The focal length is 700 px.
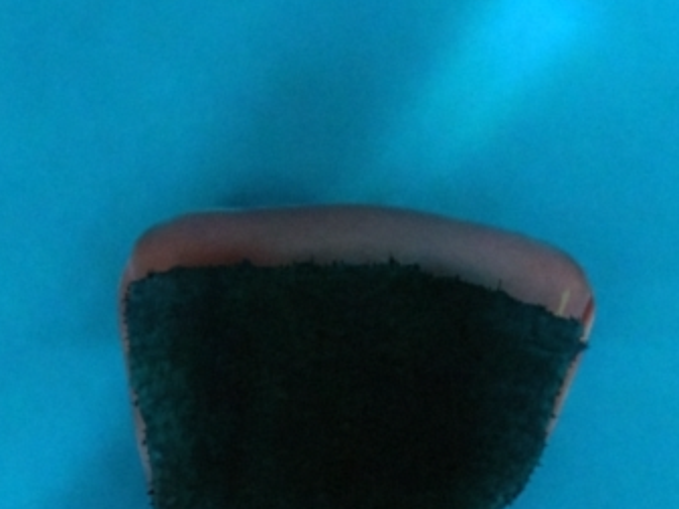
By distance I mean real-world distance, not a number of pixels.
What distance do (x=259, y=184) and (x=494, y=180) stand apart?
0.146 feet

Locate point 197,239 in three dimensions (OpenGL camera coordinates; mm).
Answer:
(-17, 2, -84)

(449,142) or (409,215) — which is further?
(449,142)

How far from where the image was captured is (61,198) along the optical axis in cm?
13.7

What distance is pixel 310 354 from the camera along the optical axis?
0.236 feet

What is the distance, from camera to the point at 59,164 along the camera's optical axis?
13.7 cm

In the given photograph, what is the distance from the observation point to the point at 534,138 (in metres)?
0.135

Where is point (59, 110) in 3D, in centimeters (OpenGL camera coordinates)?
(-5.5, 2.8, -13.6)

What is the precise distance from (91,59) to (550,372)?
10.6cm

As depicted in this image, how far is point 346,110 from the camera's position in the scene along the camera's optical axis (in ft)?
0.444

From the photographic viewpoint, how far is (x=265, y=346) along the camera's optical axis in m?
0.073

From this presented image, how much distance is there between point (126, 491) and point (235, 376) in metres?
0.085

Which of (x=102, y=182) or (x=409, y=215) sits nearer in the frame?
(x=409, y=215)

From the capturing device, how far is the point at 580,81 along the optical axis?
13.5 centimetres

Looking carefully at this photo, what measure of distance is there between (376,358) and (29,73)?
101mm

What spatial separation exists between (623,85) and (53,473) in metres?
0.135

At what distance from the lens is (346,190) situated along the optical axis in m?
0.136

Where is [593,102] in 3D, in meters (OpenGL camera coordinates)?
(0.046, 0.028, -0.135)

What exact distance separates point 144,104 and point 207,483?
0.282ft

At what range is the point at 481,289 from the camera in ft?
0.234
